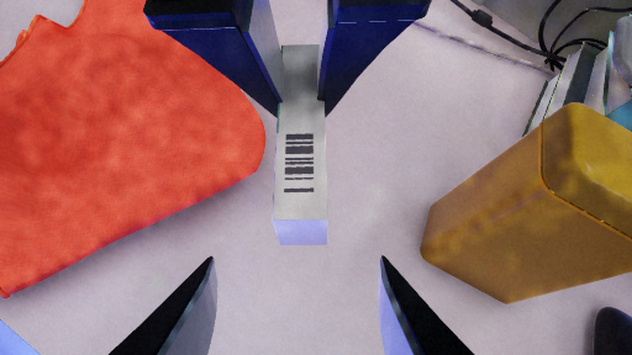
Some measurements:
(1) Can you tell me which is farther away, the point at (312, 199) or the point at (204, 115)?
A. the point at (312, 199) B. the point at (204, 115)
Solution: B
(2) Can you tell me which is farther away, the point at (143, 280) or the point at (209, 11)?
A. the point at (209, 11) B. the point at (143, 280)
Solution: B
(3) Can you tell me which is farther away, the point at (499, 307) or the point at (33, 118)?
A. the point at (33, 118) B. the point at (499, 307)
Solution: B
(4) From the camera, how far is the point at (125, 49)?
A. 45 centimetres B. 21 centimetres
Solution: B
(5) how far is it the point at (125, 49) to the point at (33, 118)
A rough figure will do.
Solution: 6 centimetres
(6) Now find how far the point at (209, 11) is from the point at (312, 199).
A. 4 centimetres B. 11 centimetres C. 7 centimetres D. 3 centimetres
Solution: C
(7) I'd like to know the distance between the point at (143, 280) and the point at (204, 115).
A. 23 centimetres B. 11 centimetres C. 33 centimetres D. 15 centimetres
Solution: B
